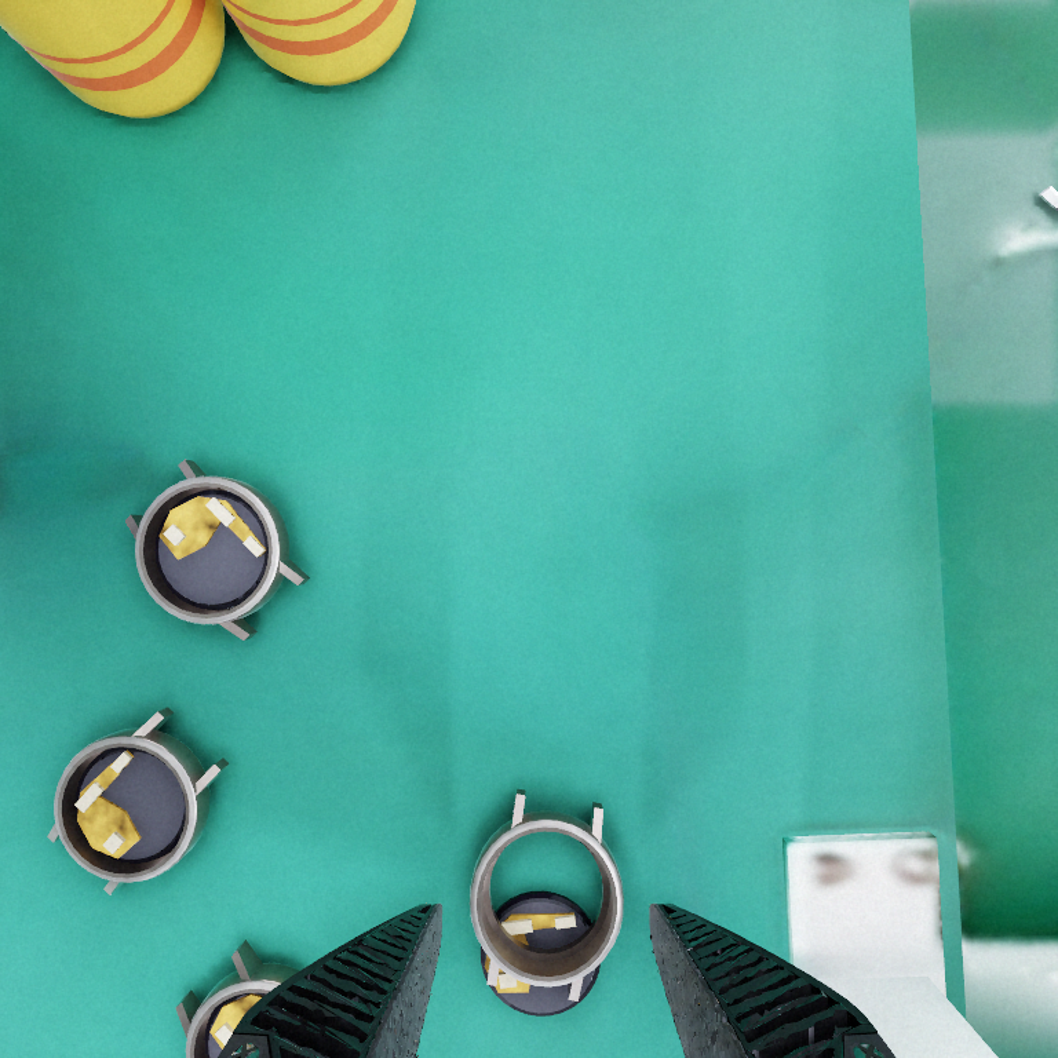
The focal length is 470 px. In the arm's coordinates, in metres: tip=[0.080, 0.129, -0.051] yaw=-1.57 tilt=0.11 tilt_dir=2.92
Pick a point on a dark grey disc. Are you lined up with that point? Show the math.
Dark grey disc: at (544, 922)
Going straight down, the gripper lands at: (544, 877)
Offset right in the picture ~ 0.000 m
Offset up in the picture ~ -0.010 m
Picture right, in the arm's axes = (cos(yaw), sin(yaw)) = (cos(-1.57), sin(-1.57)) = (0.001, -1.000)
Picture up, in the arm's axes = (-sin(yaw), cos(yaw)) = (1.000, 0.001)
Move = offset right * picture right + offset up * picture up = 0.000 * (0.001, -1.000) + (-0.010) * (1.000, 0.001) = (-0.010, 0.000) m
Goal = tip + move = (0.080, 0.129) + (-0.010, 0.000) = (0.070, 0.129) m
Length of the move = sqrt((-0.010)**2 + 0.000**2) = 0.010 m
Lined up (within 0.02 m)? 0.010 < 0.02, so yes
